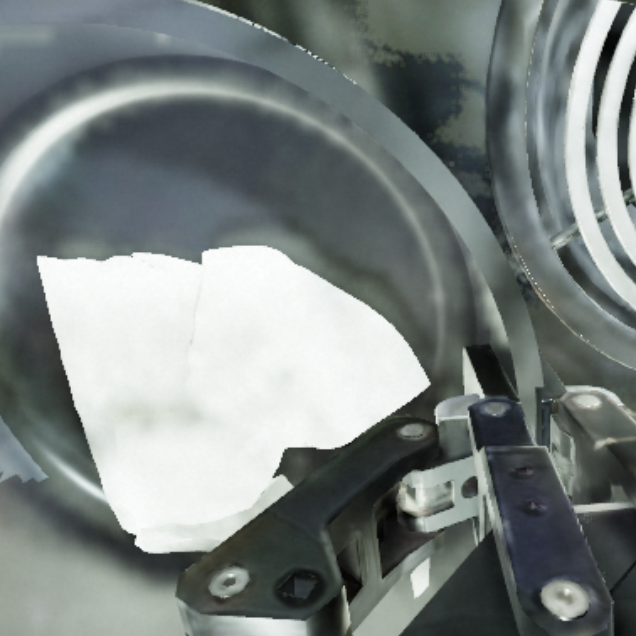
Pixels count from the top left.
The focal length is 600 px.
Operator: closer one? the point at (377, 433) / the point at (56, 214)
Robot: point at (377, 433)
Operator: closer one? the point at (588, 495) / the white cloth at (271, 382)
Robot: point at (588, 495)
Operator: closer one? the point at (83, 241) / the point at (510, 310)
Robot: point at (510, 310)
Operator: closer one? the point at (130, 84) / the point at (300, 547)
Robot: point at (300, 547)
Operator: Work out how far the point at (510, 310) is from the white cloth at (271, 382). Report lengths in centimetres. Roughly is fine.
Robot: 10
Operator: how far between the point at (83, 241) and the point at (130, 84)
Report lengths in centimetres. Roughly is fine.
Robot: 5
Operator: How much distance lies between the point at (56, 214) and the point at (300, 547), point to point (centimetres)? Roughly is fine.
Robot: 16
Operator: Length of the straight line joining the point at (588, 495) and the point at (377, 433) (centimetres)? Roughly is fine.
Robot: 4
